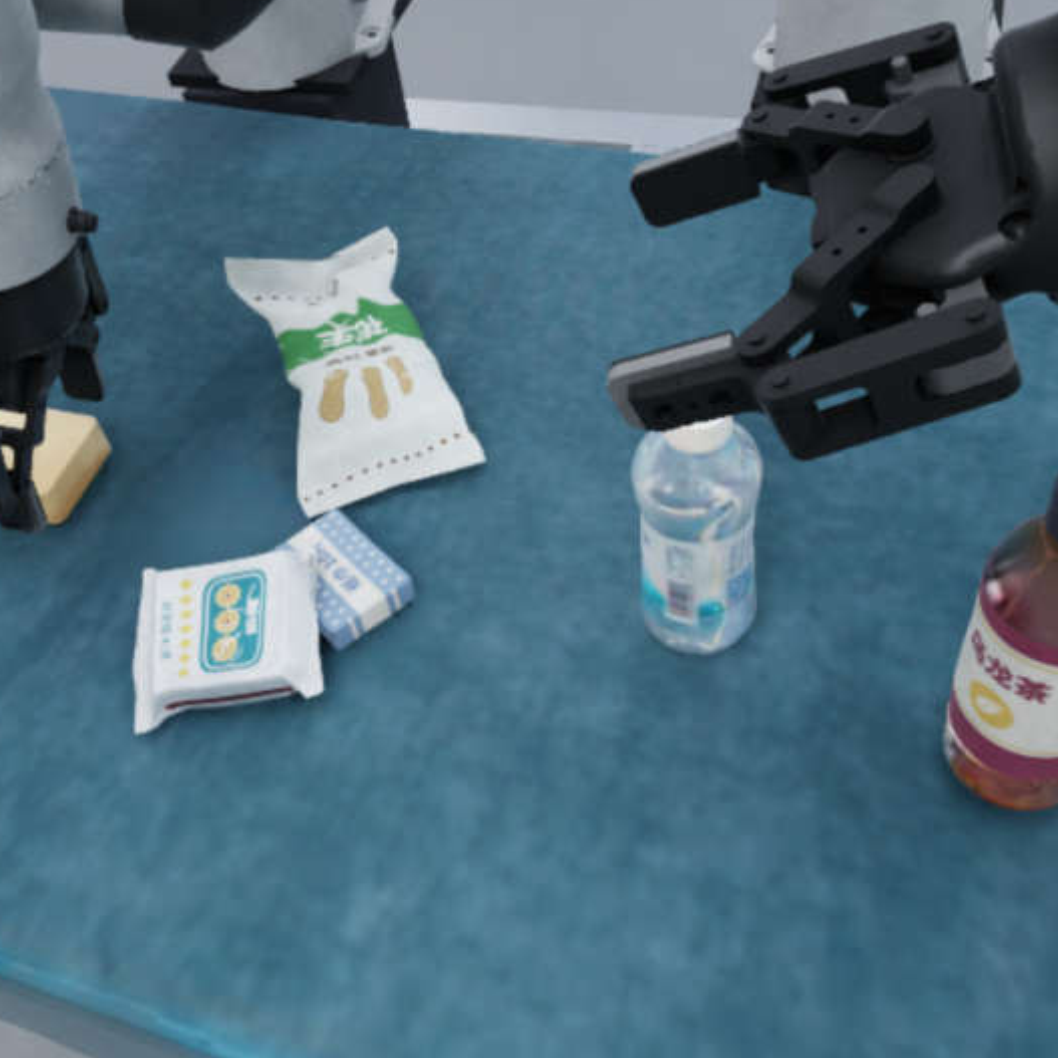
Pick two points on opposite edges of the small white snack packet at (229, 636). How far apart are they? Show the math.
True size: about 10.3 cm
Edges: (134, 652), (317, 622)
Size in pixels = sqrt((317 - 134)^2 + (652 - 622)^2) = 185 px
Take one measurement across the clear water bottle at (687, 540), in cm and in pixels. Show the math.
True size: about 5.3 cm
Edges: (640, 543), (752, 536)
Size in pixels = sqrt((752 - 640)^2 + (543 - 536)^2) = 112 px
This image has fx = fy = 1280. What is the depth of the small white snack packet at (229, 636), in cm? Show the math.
Distance = focal length * true size / size in pixels = 1280 * 10.3 / 185 = 71.3 cm
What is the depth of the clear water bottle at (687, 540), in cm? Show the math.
Distance = focal length * true size / size in pixels = 1280 * 5.3 / 112 = 60.6 cm
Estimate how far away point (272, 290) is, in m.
0.84
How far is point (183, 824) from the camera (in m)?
0.64
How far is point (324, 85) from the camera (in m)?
1.06
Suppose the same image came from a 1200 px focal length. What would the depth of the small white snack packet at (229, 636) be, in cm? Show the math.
Distance = focal length * true size / size in pixels = 1200 * 10.3 / 185 = 66.8 cm
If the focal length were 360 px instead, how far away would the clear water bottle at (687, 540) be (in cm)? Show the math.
Distance = focal length * true size / size in pixels = 360 * 5.3 / 112 = 17.0 cm
